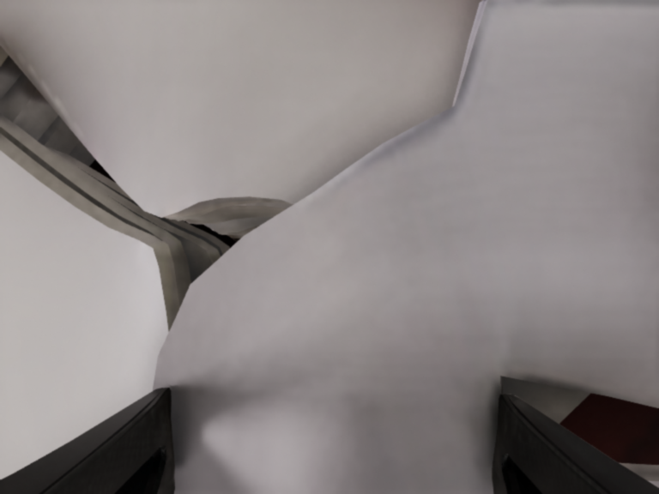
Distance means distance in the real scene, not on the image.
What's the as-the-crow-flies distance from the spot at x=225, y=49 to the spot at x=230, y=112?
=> 1.7 centimeters
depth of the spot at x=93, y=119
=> 10.8 centimeters
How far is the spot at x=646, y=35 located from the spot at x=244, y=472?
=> 13.2 centimeters
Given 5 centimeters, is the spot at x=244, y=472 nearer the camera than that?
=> nope
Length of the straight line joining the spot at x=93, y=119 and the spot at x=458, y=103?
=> 9.2 centimeters
